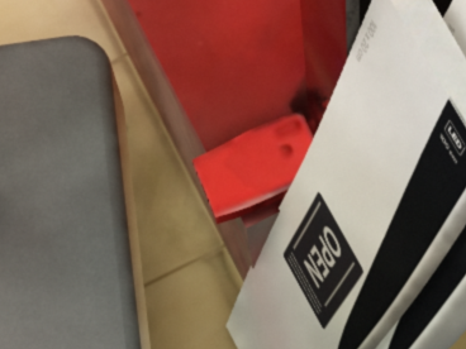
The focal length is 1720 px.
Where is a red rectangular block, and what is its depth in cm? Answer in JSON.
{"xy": [239, 186], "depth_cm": 224.9}
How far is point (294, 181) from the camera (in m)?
2.179
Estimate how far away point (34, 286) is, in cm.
246.1
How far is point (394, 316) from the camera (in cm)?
210.2
